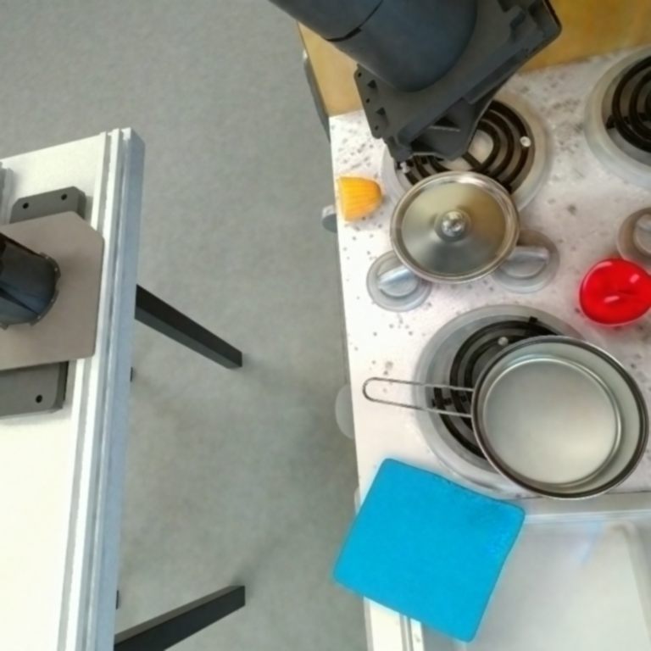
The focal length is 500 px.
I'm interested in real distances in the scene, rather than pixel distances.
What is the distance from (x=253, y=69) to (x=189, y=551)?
1.195 metres

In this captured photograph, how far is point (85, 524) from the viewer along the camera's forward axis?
333mm

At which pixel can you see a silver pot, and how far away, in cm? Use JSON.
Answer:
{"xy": [575, 442], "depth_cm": 32.0}

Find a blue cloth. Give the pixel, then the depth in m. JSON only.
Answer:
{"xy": [424, 575], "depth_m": 0.331}

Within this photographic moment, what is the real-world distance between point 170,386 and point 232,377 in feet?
0.486

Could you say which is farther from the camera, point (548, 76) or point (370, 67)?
point (548, 76)

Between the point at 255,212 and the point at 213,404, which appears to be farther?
the point at 255,212

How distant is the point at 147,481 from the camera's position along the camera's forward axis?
1.052m

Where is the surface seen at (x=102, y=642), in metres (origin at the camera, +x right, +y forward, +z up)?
(-0.151, 0.338, -0.215)

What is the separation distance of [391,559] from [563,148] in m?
0.344

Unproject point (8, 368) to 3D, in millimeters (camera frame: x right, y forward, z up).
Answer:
(-245, 385, -33)

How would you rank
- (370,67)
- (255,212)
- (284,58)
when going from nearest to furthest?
(370,67) < (255,212) < (284,58)

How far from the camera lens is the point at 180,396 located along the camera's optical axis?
3.593 feet

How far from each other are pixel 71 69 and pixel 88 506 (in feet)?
5.307

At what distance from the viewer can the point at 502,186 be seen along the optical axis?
1.274ft

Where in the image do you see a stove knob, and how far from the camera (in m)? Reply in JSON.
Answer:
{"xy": [523, 264], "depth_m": 0.373}

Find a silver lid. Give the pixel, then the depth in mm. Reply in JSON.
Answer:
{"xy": [435, 242], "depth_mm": 384}

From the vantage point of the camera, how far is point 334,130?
0.467 metres

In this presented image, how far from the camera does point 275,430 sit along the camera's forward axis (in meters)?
1.020

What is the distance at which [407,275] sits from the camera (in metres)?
0.389

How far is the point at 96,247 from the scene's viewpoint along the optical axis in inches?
15.77
